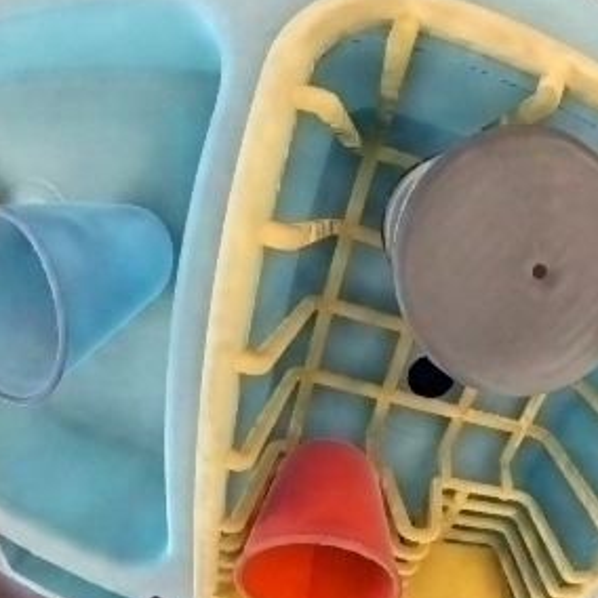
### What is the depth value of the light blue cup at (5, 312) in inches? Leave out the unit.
4.0

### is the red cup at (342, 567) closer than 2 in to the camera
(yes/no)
no

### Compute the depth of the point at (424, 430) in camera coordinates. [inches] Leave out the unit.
5.5

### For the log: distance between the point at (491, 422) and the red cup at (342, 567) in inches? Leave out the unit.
2.8

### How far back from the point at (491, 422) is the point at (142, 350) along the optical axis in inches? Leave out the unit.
1.1

